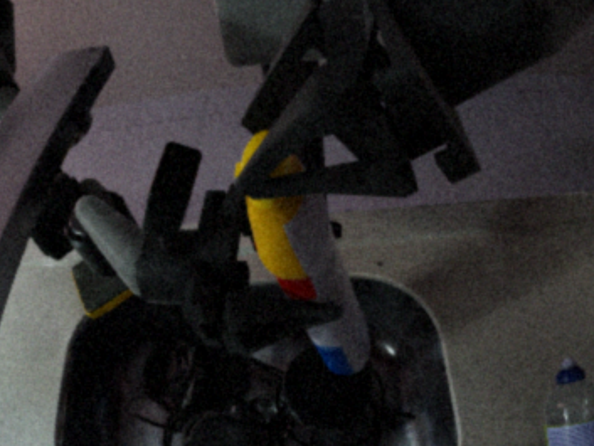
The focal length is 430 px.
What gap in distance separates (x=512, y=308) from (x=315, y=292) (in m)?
0.303

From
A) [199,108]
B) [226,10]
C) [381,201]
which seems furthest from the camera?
[199,108]

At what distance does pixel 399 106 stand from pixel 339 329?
0.222m

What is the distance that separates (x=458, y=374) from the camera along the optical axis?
0.413 metres

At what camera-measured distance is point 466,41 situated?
5.32 inches

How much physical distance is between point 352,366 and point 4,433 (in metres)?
0.445

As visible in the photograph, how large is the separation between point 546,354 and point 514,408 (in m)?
0.077

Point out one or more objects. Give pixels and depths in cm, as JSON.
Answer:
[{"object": "stove grate", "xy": [381, 414], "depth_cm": 46.8}, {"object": "black burner", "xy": [189, 357], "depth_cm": 56.6}, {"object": "chrome tap", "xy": [63, 93], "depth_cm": 11.7}, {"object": "clear bottle", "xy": [574, 408], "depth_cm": 27.2}]

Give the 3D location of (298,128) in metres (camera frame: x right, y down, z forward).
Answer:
(0.000, -0.034, 0.153)

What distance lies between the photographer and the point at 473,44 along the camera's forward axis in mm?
135

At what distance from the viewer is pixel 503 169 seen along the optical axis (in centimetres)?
163.5

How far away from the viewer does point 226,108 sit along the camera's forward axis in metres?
2.036

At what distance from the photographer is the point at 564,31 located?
0.442ft

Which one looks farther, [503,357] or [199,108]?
[199,108]

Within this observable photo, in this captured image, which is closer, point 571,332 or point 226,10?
point 571,332

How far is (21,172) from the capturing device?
9.8 centimetres

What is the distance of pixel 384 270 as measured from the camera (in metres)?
0.501

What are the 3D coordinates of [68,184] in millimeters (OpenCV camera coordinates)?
(-200, -32, 335)
